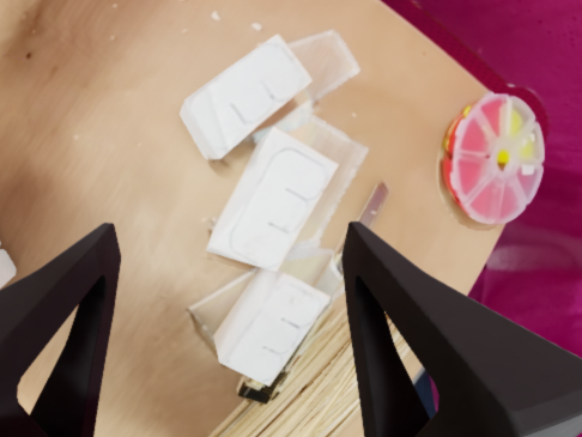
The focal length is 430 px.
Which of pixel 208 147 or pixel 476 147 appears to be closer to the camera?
pixel 208 147

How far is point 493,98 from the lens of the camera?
315 mm

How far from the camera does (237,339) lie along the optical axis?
0.271 metres

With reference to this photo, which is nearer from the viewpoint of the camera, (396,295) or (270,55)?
(396,295)

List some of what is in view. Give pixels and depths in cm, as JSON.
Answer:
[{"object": "round compartment box", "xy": [507, 150], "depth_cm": 32.8}]

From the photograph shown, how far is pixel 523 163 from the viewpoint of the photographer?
0.336 metres

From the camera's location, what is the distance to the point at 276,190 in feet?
0.846

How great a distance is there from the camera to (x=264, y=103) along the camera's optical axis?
245mm

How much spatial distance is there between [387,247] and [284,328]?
0.634ft

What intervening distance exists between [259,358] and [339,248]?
10.3 centimetres

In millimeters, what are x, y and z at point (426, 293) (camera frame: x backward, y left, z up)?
(-76, -25, -14)

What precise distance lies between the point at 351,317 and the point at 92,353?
0.066m

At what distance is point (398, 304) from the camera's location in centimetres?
8.1

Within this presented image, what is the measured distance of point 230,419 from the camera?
33.6cm

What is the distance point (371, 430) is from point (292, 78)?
204 mm

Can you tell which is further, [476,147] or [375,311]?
[476,147]

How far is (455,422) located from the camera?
5.8cm

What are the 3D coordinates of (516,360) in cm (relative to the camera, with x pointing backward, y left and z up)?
(-5.5, -3.3, -2.2)
